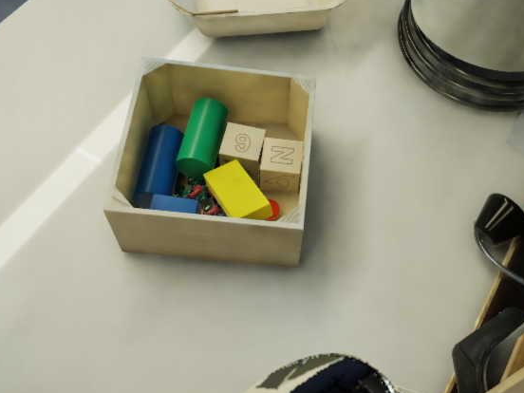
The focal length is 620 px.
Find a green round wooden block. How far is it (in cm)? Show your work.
Location: (201, 157)
Endpoints: (191, 177), (215, 99)
Size in pixels = √((215 − 191)² + (177 − 99)²) = 82 px
Physical size ≈ 6.2 cm
Depth = focal length × physical size ÷ size in pixels = 620 × 6.2 ÷ 82 = 46.9 cm
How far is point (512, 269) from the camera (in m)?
0.47
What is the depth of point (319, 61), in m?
0.55
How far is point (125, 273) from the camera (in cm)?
44.4
